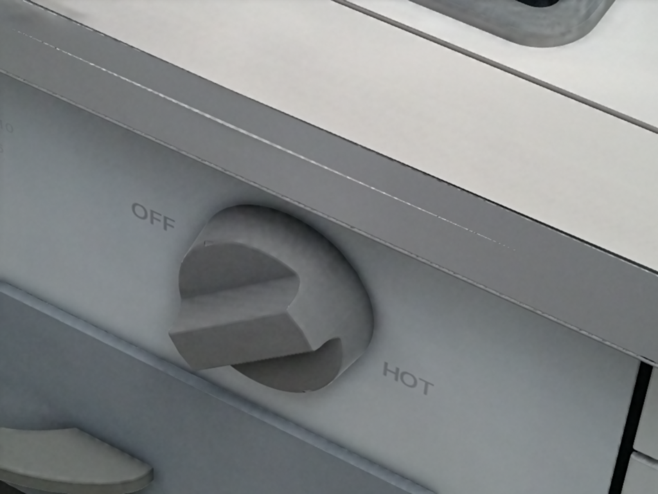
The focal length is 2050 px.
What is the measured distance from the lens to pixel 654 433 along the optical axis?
43.7 cm

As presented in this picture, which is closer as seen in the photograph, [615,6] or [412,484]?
[615,6]

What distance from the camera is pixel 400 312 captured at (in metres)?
0.457

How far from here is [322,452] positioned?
498 millimetres

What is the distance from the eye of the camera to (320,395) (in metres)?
0.491

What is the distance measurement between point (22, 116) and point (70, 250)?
4.0 centimetres

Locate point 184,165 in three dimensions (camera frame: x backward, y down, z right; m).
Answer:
(-0.464, -0.018, -0.033)

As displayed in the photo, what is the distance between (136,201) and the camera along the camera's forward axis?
1.580 feet

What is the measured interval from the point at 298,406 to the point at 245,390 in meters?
0.015

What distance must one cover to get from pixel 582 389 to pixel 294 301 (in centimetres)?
6.5

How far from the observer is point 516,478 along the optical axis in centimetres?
47.1

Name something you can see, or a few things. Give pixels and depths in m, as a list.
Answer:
- oven knob (261, 288): 0.456 m

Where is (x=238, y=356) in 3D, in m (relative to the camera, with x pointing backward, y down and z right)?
(-0.462, 0.025, -0.020)

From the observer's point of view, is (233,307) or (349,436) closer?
(233,307)

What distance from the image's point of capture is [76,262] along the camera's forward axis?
50.9cm

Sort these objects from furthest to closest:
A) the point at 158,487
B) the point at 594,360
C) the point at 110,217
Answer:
the point at 158,487 > the point at 110,217 > the point at 594,360

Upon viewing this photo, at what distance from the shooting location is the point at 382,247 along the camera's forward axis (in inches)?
17.57
